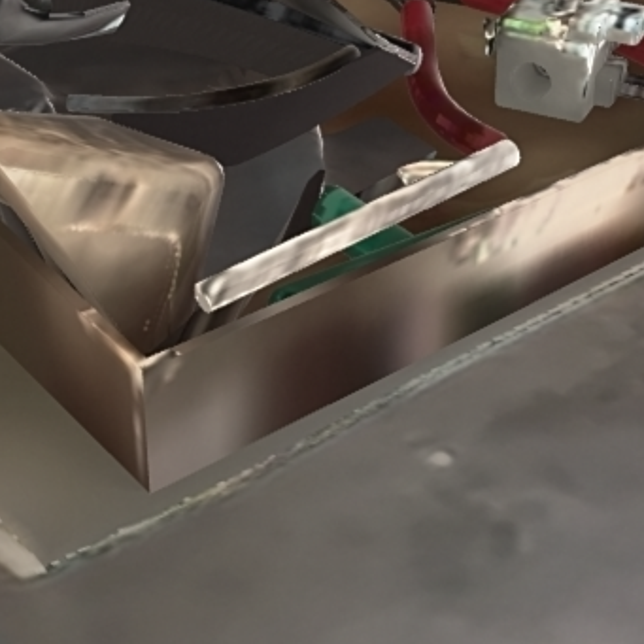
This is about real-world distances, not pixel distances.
**What's the length of the vector from the spot at pixel (4, 327) to the spot at pixel (446, 312)?**
About 12 centimetres.

**The spot at pixel (163, 338) from the spot at pixel (342, 342), distance?**
About 5 centimetres.

**how far between the spot at pixel (85, 101) and the spot at pixel (142, 306)**
About 7 centimetres.

